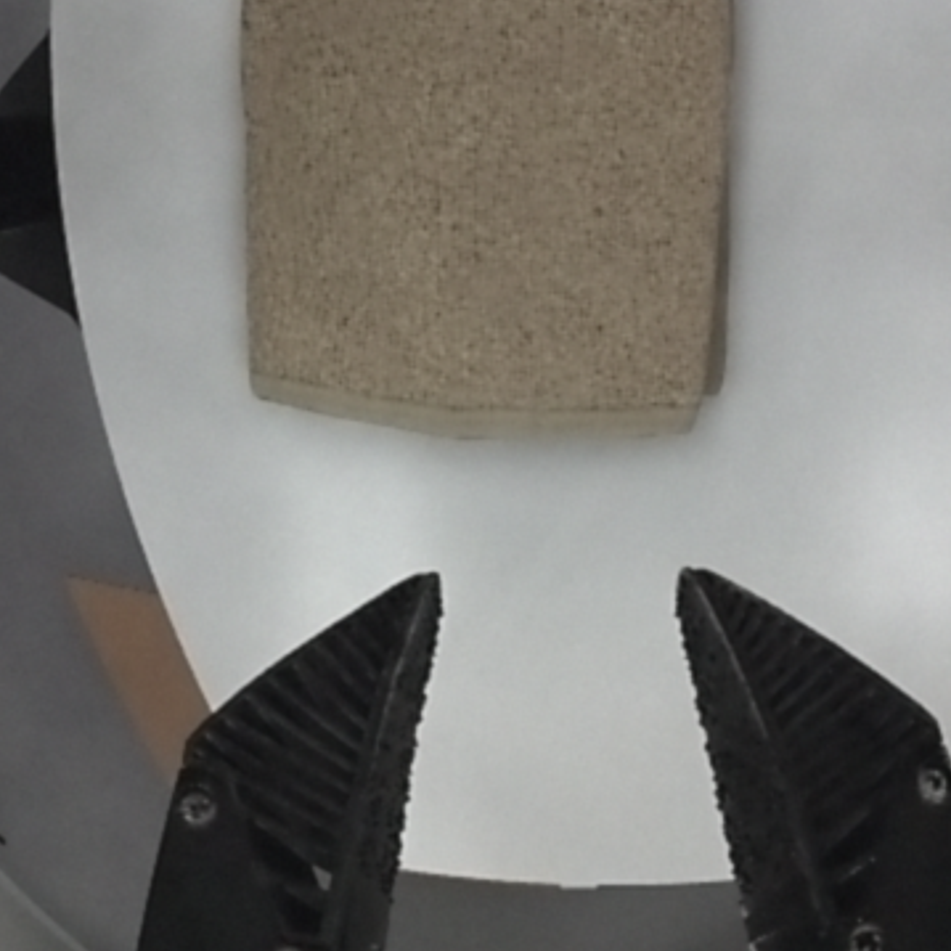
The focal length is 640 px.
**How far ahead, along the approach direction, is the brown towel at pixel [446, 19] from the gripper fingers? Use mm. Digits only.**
146

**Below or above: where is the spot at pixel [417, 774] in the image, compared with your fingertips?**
below

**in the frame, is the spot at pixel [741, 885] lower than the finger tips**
yes

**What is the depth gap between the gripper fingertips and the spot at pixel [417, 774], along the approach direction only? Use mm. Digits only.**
89

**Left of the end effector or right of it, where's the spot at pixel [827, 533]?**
right

